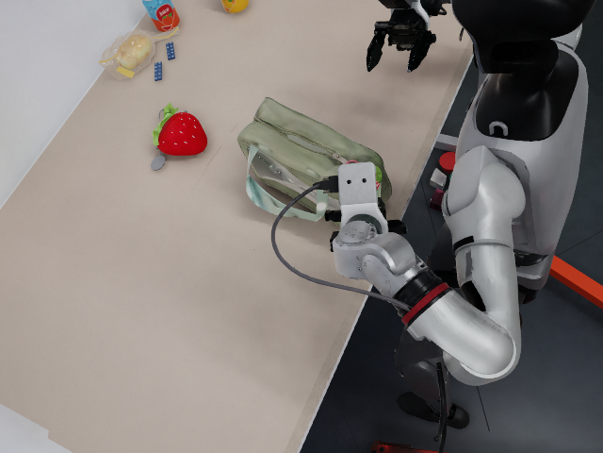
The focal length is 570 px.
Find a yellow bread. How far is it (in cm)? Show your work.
Pixel: (130, 61)
Endpoints: (126, 33), (151, 58)
Apparent size = √((151 - 126)² + (58 - 33)²) = 35 px
Physical size ≈ 8.0 cm
Distance from the camera = focal length · physical size / apparent size = 570 · 8.0 / 35 = 130.3 cm
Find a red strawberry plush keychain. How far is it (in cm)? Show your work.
Pixel: (173, 140)
Endpoints: (152, 140), (199, 121)
Apparent size = √((199 - 152)² + (140 - 121)²) = 51 px
Physical size ≈ 9.9 cm
Distance from the camera = focal length · physical size / apparent size = 570 · 9.9 / 51 = 110.6 cm
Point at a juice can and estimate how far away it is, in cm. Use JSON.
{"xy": [158, 8], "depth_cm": 128.2}
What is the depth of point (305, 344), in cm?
90.4
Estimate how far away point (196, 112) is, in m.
1.198
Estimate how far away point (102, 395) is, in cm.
92.9
